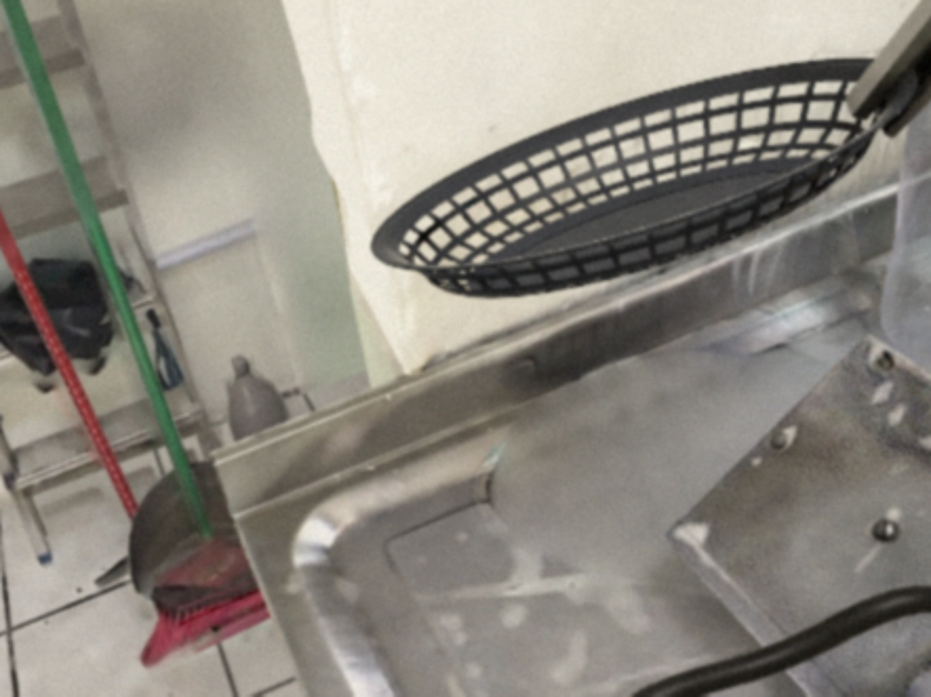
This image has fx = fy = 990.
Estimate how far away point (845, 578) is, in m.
0.392
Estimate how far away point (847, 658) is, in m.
0.378
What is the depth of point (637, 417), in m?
0.588
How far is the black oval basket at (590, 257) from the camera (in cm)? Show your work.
True size ~ 22.4 cm
Edge pixels: (391, 267), (915, 92)
Size in pixels = sqrt((915 - 391)**2 + (267 - 92)**2) = 552 px
Depth = focal length * true size / size in pixels = 990 * 22.4 / 552 = 40.2 cm
